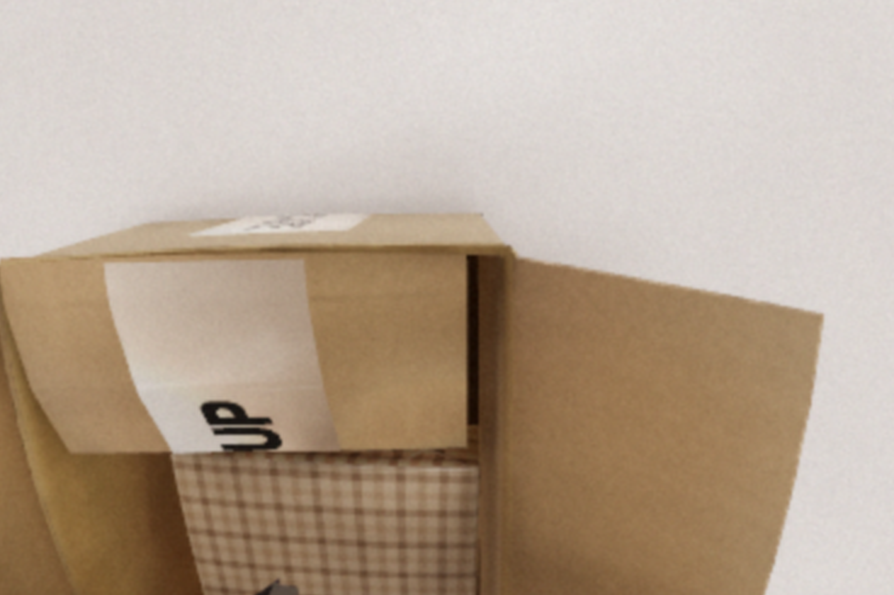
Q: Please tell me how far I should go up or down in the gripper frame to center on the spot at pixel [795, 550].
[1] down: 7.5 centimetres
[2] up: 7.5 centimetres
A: [1]
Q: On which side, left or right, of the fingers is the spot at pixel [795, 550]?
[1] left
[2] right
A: [2]
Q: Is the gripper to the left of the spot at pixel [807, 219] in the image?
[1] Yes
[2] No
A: [1]
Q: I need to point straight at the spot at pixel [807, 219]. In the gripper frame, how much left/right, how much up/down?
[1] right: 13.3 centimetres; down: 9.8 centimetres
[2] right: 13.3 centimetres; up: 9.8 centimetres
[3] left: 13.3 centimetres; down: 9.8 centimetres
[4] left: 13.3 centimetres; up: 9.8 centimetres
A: [2]
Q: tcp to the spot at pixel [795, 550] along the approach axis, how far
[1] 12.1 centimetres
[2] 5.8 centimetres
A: [1]
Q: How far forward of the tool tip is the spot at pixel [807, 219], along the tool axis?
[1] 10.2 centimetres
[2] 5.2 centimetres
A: [1]
